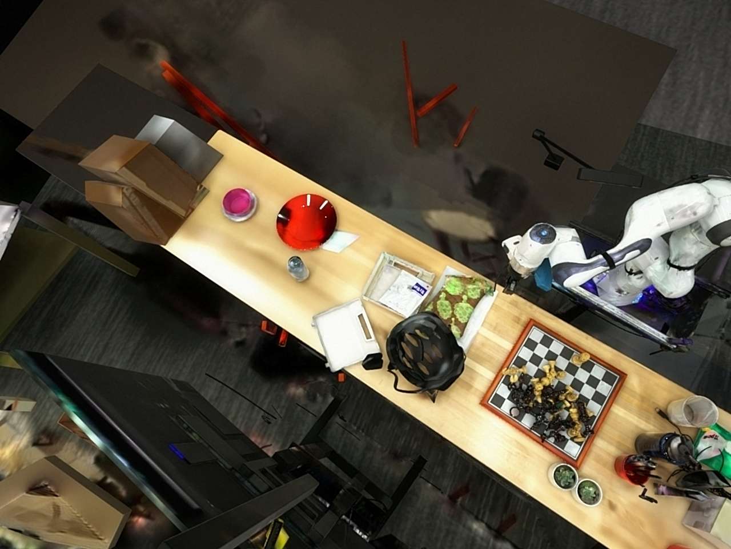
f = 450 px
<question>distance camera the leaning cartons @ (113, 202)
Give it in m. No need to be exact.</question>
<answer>1.6m.</answer>
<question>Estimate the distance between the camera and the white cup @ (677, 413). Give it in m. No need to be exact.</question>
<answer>1.5m.</answer>
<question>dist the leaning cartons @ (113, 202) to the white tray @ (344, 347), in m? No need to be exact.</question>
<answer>1.0m.</answer>
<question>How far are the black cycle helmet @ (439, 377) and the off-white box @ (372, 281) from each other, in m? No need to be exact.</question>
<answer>0.5m.</answer>
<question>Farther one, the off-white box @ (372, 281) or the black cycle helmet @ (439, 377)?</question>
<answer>The off-white box.</answer>
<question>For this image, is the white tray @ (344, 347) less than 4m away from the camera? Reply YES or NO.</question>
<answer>YES.</answer>
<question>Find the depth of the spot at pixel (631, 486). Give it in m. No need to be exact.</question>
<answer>1.5m.</answer>
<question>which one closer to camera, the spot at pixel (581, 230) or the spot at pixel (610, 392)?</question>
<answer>The spot at pixel (610, 392).</answer>
